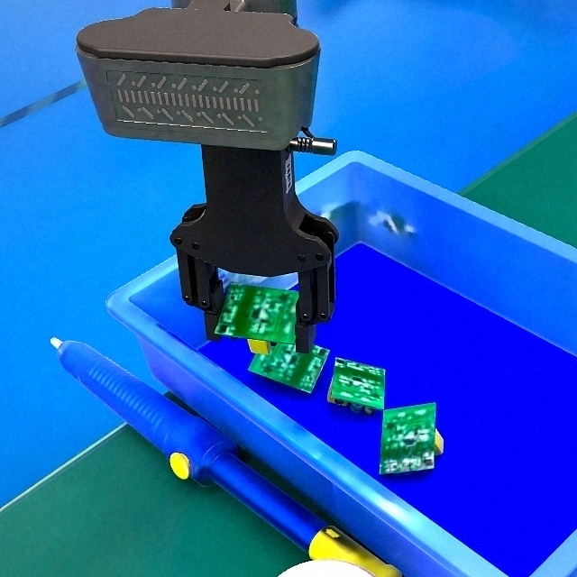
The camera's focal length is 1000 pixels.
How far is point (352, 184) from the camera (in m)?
0.798
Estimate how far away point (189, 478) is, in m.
0.653
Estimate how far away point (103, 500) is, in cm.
64.6
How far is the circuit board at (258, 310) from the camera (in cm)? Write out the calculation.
True span ≈ 3.9 cm
Opposite edges: (253, 352), (261, 286)
Span in pixels = √((261 - 253)² + (352 - 286)²) = 66 px
Distance from the camera = focal length · true span / span in pixels = 1000 · 3.9 / 66 = 59.1 cm
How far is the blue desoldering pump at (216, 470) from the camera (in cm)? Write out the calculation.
True span ≈ 3.2 cm
Opposite edges: (205, 486), (235, 445)
Span in pixels = √((235 - 205)² + (486 - 445)²) = 51 px
Distance from the camera = focal length · true span / span in pixels = 1000 · 3.2 / 51 = 62.7 cm
